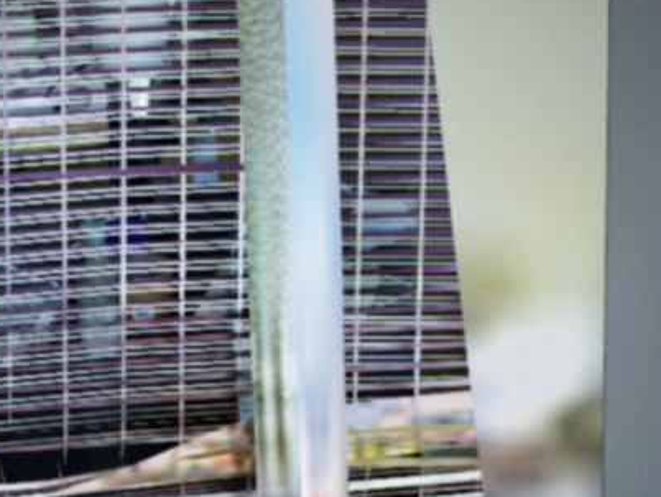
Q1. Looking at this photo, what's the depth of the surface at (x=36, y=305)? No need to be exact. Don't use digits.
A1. Four hundred sixteen centimetres.

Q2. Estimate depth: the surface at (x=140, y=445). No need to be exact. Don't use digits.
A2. Three hundred ninety-three centimetres.

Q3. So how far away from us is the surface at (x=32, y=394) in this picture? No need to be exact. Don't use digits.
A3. Four hundred six centimetres.

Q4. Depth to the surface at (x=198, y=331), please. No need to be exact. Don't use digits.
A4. Four hundred twenty centimetres.

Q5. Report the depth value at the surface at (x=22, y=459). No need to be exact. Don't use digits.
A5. Three hundred ninety-one centimetres.

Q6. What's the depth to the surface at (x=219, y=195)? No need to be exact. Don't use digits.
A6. Four hundred fifty-eight centimetres.

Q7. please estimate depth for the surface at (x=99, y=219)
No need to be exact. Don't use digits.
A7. Four hundred nine centimetres.

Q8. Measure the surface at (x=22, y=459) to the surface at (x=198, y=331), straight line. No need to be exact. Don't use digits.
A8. Thirty-seven centimetres.

